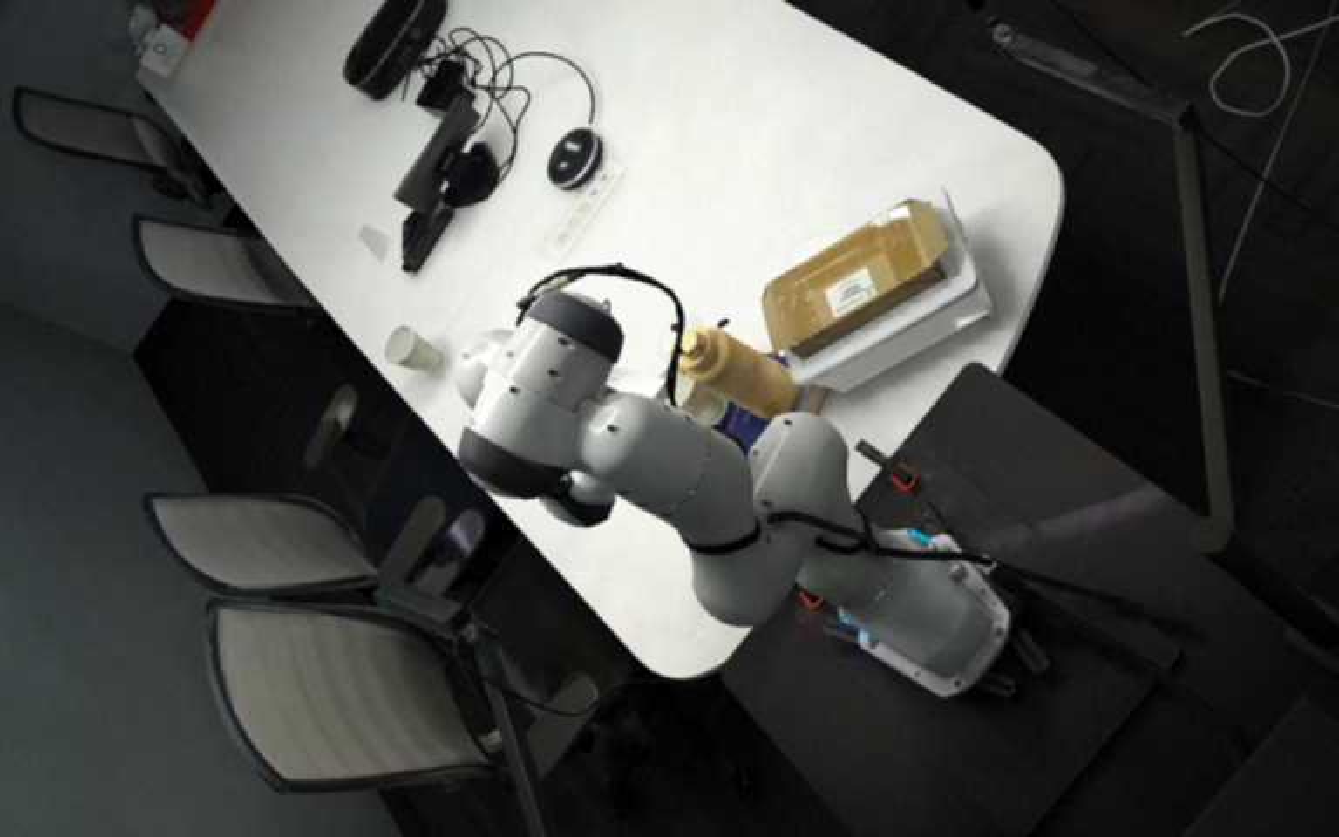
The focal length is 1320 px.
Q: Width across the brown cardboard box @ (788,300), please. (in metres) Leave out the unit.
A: 0.14
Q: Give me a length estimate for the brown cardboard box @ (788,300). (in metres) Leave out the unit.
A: 0.32
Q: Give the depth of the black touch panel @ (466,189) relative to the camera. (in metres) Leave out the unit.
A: 2.97
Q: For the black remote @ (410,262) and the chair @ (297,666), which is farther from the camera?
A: black remote
